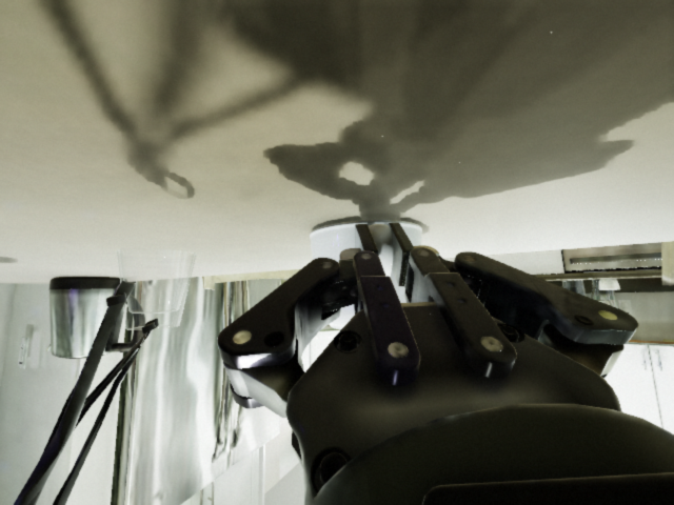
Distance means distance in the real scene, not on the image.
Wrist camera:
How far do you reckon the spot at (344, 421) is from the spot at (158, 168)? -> ~113 millimeters.
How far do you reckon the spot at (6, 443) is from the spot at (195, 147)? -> ~1793 millimeters.
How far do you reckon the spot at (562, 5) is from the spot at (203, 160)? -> ~106 millimeters.
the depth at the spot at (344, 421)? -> ~63 millimeters.
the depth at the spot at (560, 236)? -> ~277 millimeters.
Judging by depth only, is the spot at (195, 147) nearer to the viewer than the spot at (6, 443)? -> Yes.
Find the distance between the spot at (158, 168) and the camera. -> ~109 millimeters.
